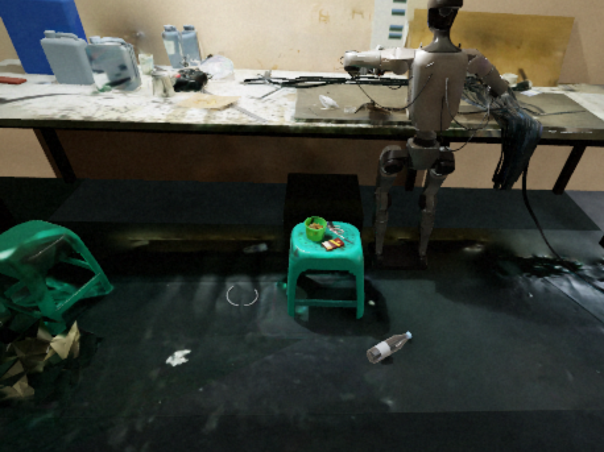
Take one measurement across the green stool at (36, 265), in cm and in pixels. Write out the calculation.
Actual span: about 40.9 cm
Endpoints: (10, 228), (67, 308)
Span in the image = sqrt((67 - 10)^2 + (308 - 228)^2) = 98 px
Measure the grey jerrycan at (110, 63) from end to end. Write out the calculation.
Actual span: about 20.5 cm
Endpoints: (91, 68), (135, 57)
Span in the image = sqrt((135 - 91)^2 + (68 - 57)^2) = 45 px
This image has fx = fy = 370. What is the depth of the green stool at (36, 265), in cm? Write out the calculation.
Depth = focal length * actual span / span in the image = 370 * 40.9 / 98 = 154.4 cm
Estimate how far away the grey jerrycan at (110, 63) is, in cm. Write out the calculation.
Depth = focal length * actual span / span in the image = 370 * 20.5 / 45 = 168.6 cm
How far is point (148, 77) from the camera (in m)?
2.001
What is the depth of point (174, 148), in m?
2.504
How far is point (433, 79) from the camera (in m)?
1.387
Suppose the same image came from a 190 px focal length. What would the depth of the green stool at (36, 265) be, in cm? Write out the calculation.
Depth = focal length * actual span / span in the image = 190 * 40.9 / 98 = 79.3 cm
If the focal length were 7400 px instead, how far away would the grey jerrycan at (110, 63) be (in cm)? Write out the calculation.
Depth = focal length * actual span / span in the image = 7400 * 20.5 / 45 = 3371.1 cm
